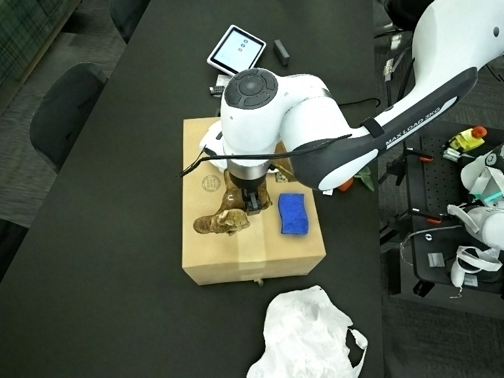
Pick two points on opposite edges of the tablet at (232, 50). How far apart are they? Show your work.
True size ≈ 19.3 cm
Edge pixels: (218, 42), (255, 64)
Size in pixels = sqrt((255 - 218)^2 + (64 - 42)^2) = 43 px
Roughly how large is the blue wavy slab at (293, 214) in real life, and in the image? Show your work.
True size ≈ 11.0 cm
Edge pixels: (293, 193), (293, 234)
Size in pixels = 234 - 193 = 41 px
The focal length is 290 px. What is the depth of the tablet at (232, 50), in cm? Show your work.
Distance from the camera = focal length * true size / size in pixels = 290 * 19.3 / 43 = 130.2 cm
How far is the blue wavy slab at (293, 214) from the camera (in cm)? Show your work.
Distance from the camera = focal length * true size / size in pixels = 290 * 11.0 / 41 = 77.8 cm
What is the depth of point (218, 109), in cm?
126.2
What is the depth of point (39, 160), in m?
1.97
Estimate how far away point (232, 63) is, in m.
1.31
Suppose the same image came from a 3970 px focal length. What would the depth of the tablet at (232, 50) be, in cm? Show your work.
Distance from the camera = focal length * true size / size in pixels = 3970 * 19.3 / 43 = 1781.9 cm
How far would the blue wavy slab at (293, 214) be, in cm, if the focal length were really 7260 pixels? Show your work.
Distance from the camera = focal length * true size / size in pixels = 7260 * 11.0 / 41 = 1947.8 cm
